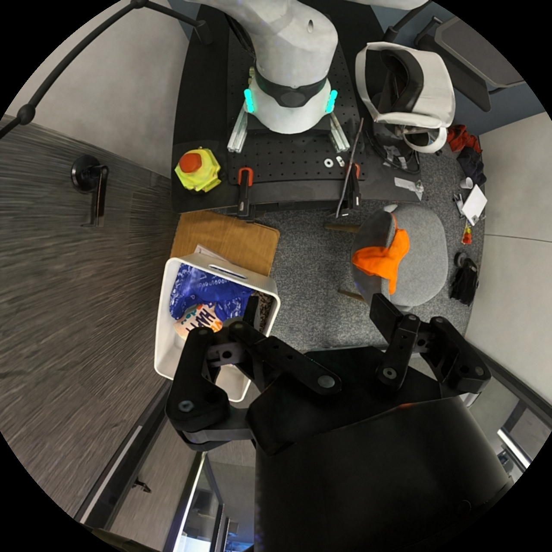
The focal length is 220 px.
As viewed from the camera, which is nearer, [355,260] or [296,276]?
[355,260]

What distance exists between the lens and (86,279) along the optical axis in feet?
1.316

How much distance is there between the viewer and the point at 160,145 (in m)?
0.824

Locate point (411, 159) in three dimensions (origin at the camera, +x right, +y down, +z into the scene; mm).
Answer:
(332, -286, 409)

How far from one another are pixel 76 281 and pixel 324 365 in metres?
0.571

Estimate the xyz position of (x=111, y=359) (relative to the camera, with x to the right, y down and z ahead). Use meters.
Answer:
(-0.510, 0.260, 0.507)

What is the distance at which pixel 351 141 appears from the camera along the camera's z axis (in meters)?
0.399

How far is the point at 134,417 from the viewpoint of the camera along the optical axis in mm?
594

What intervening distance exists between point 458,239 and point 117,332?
2.097 metres

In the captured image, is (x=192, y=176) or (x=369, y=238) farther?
(x=369, y=238)

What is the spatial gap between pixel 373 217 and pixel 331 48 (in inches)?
25.00

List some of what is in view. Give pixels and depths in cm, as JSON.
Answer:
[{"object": "yellow block", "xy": [192, 171], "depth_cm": 34.6}, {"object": "clamp", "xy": [246, 213], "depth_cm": 41.2}, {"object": "white bin", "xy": [169, 343], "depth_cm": 63.7}, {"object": "headset", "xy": [432, 95], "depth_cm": 19.6}]

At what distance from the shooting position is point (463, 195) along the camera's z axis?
3.916 feet

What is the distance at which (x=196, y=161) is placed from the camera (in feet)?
1.113

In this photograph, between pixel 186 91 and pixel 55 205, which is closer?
pixel 55 205

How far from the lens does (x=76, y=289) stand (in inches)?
14.45

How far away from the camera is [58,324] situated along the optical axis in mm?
308

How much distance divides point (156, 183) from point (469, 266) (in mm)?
1942
